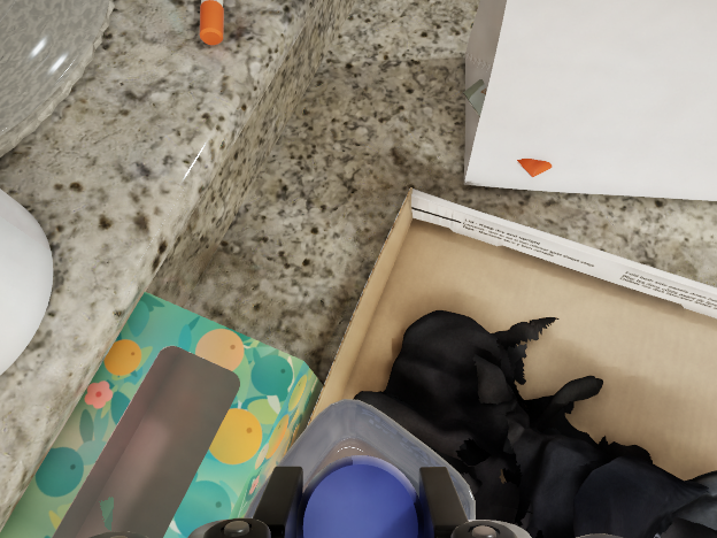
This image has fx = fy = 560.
is the woven placemat located at [27, 125] further away than 94cm from cam
(yes/no) No.
How far from the camera would you say point [685, 95] is? Give it in cm. Around 37.5cm.
What distance separates point [334, 147] from the camera? Give it in cm. Around 51.4cm.
How far off is the woven placemat located at [27, 125] from point [640, 276]? Give it in cm. Around 45.9cm.
In terms of distance to the camera, which is greater: point [195, 216] or point [380, 45]? Point [380, 45].
What is the depth value of point [527, 100]? Give it in cm. Around 39.2cm.
